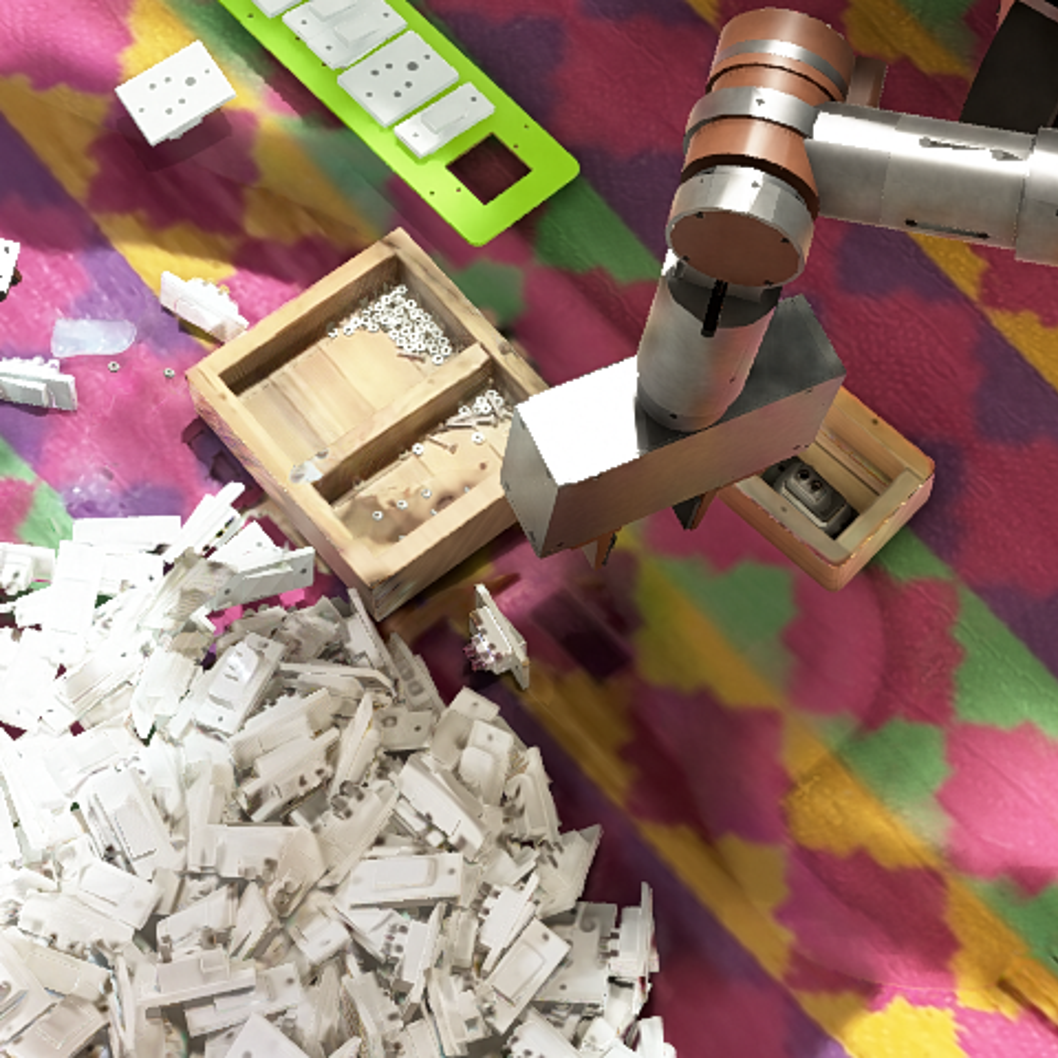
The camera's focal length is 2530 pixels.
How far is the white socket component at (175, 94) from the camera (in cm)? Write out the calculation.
Actual size ≈ 5.7 cm
Opposite edges: (134, 122), (218, 66)
Apparent size = √((218 - 134)² + (122 - 66)²) = 101 px
Depth = focal length × actual size / apparent size = 2530 × 5.7 / 101 = 142.8 cm
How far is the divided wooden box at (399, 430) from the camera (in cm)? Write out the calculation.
Actual size ≈ 17.1 cm
Opposite edges: (288, 301), (491, 537)
Apparent size = √((491 - 288)² + (537 - 301)²) = 311 px
Depth = focal length × actual size / apparent size = 2530 × 17.1 / 311 = 139.1 cm
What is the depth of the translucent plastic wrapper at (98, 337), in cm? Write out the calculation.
Actual size ≈ 4.5 cm
Opposite edges: (52, 337), (134, 337)
Apparent size = 134 - 52 = 82 px
Depth = focal length × actual size / apparent size = 2530 × 4.5 / 82 = 138.8 cm
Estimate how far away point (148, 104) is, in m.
1.431
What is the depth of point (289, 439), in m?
1.365
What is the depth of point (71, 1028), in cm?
118.3
